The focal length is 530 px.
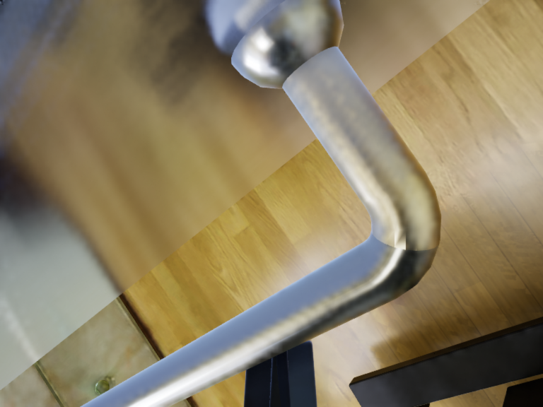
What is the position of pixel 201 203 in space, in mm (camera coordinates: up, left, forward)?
(0, 20, 150)

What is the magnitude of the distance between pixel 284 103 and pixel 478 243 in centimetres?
84.4

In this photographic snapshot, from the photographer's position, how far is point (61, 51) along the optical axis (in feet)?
0.126

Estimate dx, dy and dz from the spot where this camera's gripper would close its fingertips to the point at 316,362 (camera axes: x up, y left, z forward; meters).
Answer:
(-0.303, -0.093, 1.026)

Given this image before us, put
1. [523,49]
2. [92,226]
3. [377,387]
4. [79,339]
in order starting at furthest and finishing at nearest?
1. [79,339]
2. [377,387]
3. [523,49]
4. [92,226]

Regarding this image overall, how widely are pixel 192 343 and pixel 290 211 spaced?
96.5 centimetres

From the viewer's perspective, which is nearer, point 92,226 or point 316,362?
point 92,226

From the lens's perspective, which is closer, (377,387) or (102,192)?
(102,192)

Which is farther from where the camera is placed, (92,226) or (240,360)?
(92,226)

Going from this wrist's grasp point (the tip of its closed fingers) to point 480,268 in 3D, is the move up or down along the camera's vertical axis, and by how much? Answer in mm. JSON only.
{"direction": "down", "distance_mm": 76}

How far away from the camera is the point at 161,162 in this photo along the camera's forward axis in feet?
0.274

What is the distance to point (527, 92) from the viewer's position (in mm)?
767

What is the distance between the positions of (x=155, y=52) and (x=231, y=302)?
118.0 centimetres

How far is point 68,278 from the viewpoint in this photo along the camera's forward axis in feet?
0.414

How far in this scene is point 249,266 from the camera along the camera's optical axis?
1.140 meters

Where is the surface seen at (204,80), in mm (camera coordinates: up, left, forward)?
(14, 8, 62)

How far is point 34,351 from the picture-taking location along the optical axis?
0.819 feet

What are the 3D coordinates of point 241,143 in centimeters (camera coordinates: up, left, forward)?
(1.2, 0.6, 10.8)

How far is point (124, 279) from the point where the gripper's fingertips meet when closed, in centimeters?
12.2

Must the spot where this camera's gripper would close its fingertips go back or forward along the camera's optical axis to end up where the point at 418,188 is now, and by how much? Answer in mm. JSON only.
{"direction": "back", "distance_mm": 43}

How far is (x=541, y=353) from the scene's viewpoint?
0.758m

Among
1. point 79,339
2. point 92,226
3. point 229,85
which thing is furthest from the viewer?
point 79,339

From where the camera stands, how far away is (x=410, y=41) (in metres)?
0.121

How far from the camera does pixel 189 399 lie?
1384 mm

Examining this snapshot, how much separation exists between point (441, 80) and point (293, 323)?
2.716 feet

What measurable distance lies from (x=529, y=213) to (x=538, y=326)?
17.3 cm

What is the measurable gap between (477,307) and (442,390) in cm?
15.2
